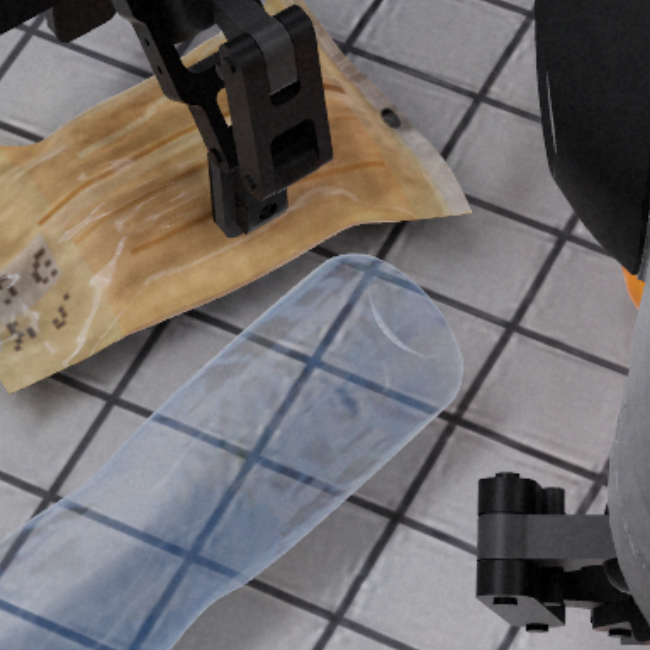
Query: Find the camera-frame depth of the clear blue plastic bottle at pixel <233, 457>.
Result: The clear blue plastic bottle at pixel <233, 457> sits about 1.001 meters away.
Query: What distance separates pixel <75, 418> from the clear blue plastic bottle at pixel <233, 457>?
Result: Approximately 0.090 meters.
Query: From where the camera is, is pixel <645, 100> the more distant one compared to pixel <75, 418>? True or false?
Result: false
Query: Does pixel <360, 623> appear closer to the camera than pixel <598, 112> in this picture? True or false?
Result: false
